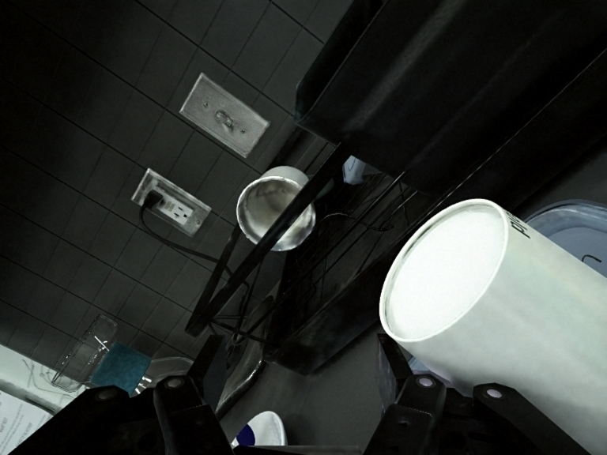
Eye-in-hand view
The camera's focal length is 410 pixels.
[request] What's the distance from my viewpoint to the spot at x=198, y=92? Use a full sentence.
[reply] The camera's distance to the spot at x=198, y=92 comes out to 54.7 cm.
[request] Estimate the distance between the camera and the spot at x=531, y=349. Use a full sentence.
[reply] The spot at x=531, y=349 appears at a camera distance of 11.7 cm.
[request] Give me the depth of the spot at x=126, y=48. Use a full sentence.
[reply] The range from the camera to the spot at x=126, y=48 is 53.2 cm.
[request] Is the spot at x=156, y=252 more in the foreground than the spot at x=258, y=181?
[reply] No
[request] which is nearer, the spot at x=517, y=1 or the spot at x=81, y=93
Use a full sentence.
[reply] Depth-wise, of the spot at x=517, y=1 and the spot at x=81, y=93, the nearer is the spot at x=517, y=1.
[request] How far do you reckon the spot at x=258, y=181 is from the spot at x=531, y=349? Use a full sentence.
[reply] The segment joining the spot at x=258, y=181 and the spot at x=531, y=349 has a length of 36.4 cm.
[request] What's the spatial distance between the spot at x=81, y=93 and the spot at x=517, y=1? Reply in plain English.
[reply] Straight-line distance, the spot at x=81, y=93 to the spot at x=517, y=1: 55.6 cm.
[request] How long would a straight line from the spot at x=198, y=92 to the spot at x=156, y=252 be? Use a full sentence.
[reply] The vector from the spot at x=198, y=92 to the spot at x=156, y=252 has a length of 27.5 cm.
